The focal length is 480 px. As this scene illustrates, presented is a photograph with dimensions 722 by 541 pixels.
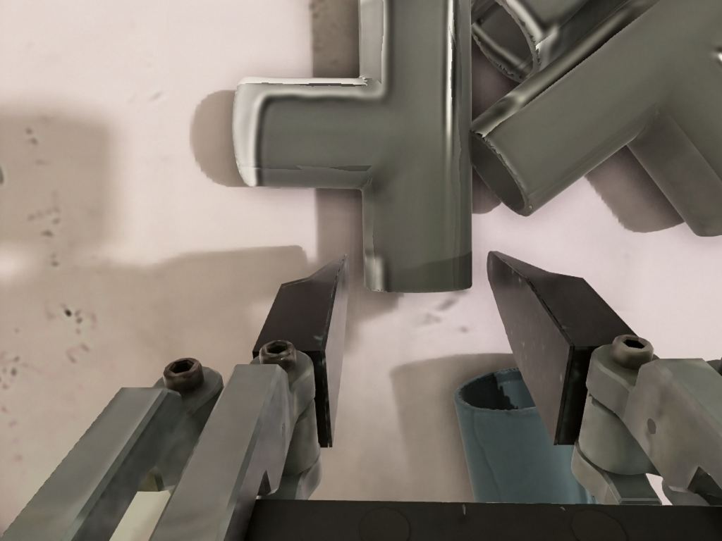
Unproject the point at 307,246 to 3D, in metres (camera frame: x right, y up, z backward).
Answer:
(-0.018, 0.008, -0.157)

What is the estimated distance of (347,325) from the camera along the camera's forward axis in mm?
158

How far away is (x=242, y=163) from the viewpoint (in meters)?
0.13

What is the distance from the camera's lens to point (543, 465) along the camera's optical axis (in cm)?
12.1

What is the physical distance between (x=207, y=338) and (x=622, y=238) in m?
0.14

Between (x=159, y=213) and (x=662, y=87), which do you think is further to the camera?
(x=159, y=213)

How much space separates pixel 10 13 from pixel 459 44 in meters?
0.14

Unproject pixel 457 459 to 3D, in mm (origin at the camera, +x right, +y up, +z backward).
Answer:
(32, -63, -160)

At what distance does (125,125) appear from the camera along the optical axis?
0.16m

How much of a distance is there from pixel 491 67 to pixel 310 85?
0.06 meters

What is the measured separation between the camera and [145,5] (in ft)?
0.51

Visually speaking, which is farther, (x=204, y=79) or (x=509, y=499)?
(x=204, y=79)

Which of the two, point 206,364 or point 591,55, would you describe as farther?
point 206,364

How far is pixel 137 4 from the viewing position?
0.15 metres

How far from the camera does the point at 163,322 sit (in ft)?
0.53

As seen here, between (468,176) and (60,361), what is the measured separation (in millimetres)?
147

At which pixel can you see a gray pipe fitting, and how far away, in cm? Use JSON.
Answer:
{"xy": [424, 84], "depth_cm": 12.1}

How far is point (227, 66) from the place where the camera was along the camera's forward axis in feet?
0.51
